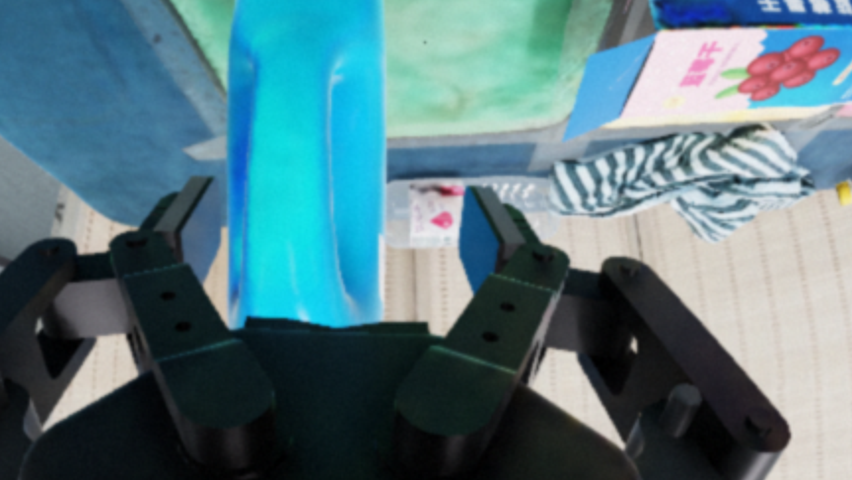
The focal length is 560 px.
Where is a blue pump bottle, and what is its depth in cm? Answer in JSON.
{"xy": [336, 279], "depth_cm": 18.1}
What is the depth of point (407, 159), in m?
0.530
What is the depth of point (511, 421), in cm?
6.9
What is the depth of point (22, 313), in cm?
8.4
